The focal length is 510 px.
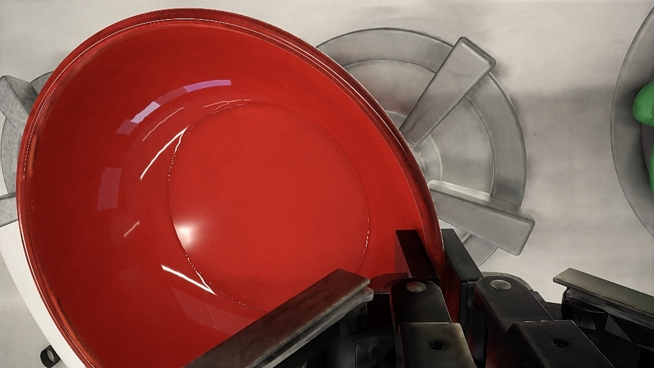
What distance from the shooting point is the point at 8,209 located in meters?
0.303

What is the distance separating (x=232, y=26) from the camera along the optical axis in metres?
0.145

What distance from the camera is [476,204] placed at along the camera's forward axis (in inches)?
8.76

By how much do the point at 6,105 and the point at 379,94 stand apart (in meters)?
0.204

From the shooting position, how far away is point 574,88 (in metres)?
0.221

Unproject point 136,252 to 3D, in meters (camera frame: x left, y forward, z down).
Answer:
(0.084, 0.227, 0.030)

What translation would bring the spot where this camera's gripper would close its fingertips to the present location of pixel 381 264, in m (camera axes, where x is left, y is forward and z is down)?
(0.011, 0.028, 0.007)

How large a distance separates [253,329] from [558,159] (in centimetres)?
18.0

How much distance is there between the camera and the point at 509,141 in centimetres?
22.4

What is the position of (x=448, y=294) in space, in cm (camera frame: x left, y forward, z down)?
(-3.4, 14.6, 3.1)

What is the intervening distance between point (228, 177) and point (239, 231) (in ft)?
0.079

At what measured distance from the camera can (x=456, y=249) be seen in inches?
5.90

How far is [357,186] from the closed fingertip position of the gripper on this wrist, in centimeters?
4.1

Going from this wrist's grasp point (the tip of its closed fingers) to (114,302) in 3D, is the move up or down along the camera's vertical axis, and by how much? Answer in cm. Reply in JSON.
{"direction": "down", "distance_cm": 2.6}

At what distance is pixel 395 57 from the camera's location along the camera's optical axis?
8.97 inches

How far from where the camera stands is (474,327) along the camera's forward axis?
12.6cm

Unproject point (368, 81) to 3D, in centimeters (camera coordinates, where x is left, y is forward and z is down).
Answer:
(-1.9, 23.9, -4.8)

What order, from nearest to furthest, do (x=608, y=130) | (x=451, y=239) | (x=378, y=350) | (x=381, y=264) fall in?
(x=378, y=350) < (x=451, y=239) < (x=381, y=264) < (x=608, y=130)

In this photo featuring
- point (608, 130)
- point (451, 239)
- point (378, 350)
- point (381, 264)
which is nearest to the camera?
point (378, 350)

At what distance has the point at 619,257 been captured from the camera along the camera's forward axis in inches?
9.26

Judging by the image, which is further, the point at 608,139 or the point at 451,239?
the point at 608,139

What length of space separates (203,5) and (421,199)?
175 mm

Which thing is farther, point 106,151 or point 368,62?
point 368,62

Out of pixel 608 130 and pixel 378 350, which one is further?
pixel 608 130

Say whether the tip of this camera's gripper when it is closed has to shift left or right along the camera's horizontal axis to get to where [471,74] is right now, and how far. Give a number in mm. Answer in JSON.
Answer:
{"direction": "right", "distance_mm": 27}

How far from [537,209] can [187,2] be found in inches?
7.85

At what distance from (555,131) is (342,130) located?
0.103 meters
